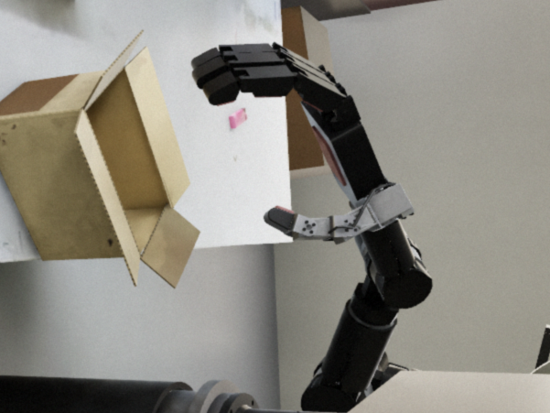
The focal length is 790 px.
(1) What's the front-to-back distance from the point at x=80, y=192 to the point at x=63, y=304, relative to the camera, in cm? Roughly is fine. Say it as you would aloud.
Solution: one hundred fifty centimetres
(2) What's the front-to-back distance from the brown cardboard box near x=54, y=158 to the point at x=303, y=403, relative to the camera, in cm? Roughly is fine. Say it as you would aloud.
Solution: forty-one centimetres
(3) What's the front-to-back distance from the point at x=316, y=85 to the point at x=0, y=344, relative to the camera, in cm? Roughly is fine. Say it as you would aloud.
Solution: one hundred twenty-four centimetres
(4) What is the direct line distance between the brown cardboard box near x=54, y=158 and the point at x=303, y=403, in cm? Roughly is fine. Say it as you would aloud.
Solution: sixty-two centimetres
